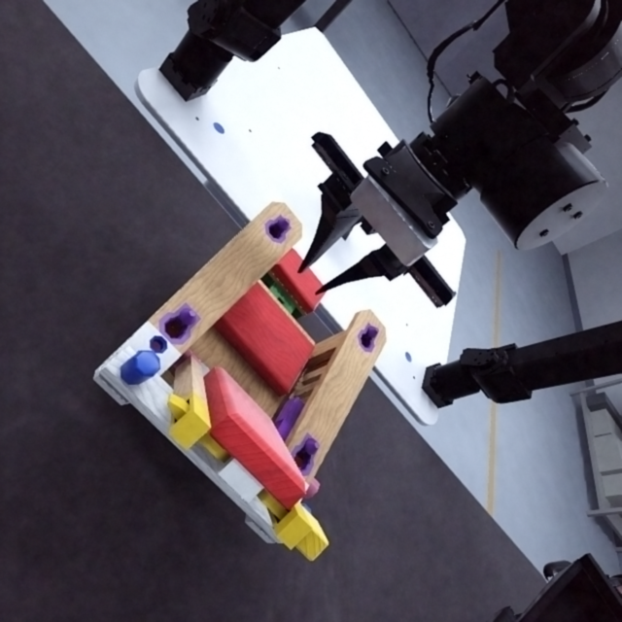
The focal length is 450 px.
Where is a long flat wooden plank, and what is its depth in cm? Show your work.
Position in the image: (206, 283)
Edge pixels: (184, 285), (217, 320)
Span in pixels = sqrt((217 - 184)^2 + (320 - 285)^2) = 48 px
Actual span ≈ 3.6 cm
Depth = focal length * actual span / span in pixels = 450 * 3.6 / 48 = 33.8 cm
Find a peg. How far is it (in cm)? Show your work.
Position in the image: (134, 364)
Edge pixels: (132, 356), (148, 378)
Span in pixels = sqrt((148 - 132)^2 + (378 - 356)^2) = 27 px
Actual span ≈ 1.6 cm
Depth = focal length * actual span / span in pixels = 450 * 1.6 / 27 = 26.7 cm
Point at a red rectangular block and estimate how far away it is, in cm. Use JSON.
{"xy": [231, 415], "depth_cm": 23.1}
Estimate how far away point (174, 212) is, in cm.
53.0
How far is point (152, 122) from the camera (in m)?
1.66
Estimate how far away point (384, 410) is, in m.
0.67
